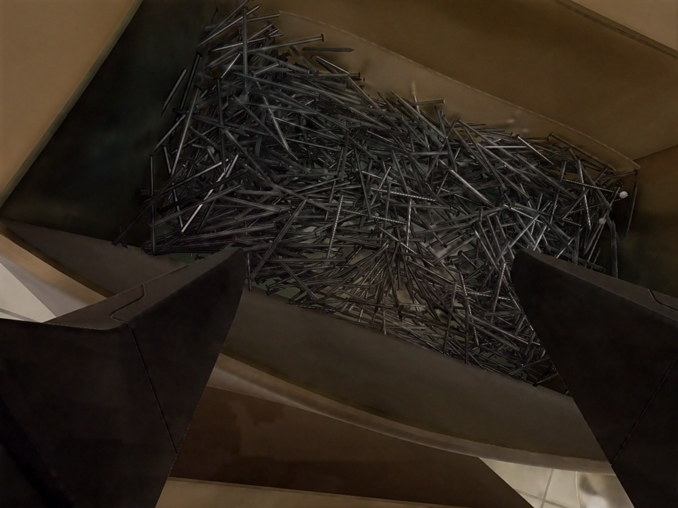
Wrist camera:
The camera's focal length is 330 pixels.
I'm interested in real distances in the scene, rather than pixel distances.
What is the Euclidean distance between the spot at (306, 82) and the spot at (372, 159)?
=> ~9.1 cm
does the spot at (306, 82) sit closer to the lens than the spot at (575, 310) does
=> No
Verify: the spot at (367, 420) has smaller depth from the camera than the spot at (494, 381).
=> Yes
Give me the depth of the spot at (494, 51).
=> ~28.7 cm
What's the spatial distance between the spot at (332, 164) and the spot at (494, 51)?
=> ~16.8 cm
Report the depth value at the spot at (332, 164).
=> ~31.9 cm
